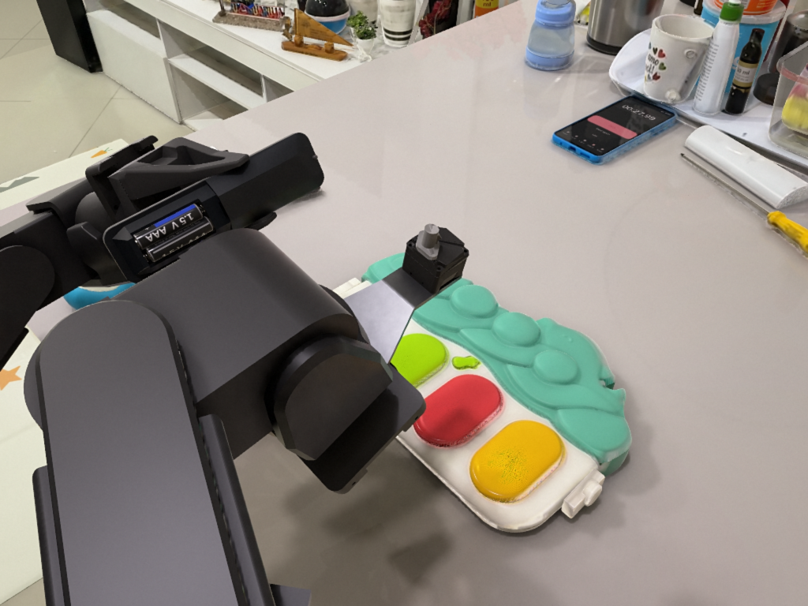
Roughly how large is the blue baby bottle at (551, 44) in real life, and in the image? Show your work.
Real span ≈ 7.1 cm
Edges: (527, 42), (574, 46)
Span in pixels = √((574 − 527)² + (46 − 42)²) = 47 px
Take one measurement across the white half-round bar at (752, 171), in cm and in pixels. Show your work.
Real span ≈ 15.8 cm
Edges: (690, 134), (800, 200)
Span in pixels = √((800 − 690)² + (200 − 134)²) = 128 px
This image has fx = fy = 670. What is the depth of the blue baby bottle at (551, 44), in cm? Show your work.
Depth = focal length × real span ÷ span in pixels = 670 × 7.1 ÷ 47 = 101.2 cm
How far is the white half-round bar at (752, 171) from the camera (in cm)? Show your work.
Depth = focal length × real span ÷ span in pixels = 670 × 15.8 ÷ 128 = 82.7 cm
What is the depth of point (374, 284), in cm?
36.0
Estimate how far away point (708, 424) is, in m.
0.548
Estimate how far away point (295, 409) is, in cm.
25.8
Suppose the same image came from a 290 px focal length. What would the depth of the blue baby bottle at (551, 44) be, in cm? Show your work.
Depth = focal length × real span ÷ span in pixels = 290 × 7.1 ÷ 47 = 43.8 cm
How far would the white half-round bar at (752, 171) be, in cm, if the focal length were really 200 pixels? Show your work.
Depth = focal length × real span ÷ span in pixels = 200 × 15.8 ÷ 128 = 24.7 cm
